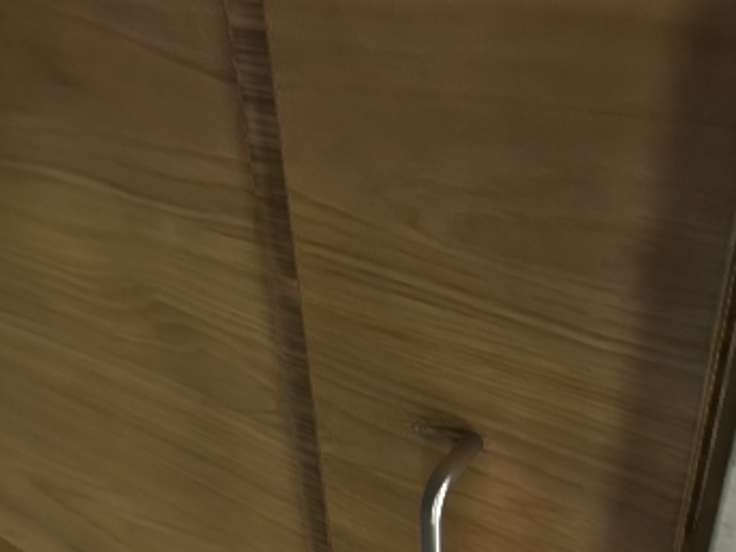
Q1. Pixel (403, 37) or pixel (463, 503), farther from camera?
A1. pixel (463, 503)

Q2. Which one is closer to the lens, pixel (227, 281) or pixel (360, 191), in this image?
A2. pixel (360, 191)

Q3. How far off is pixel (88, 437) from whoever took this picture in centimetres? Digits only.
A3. 45.8

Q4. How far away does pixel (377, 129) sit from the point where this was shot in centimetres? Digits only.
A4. 23.3

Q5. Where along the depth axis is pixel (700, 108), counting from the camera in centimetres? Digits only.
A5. 17.3

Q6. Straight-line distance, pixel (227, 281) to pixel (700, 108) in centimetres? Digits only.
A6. 20.2

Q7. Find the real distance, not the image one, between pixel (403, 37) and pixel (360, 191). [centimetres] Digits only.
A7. 5.3

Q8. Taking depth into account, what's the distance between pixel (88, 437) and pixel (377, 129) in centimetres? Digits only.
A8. 30.9

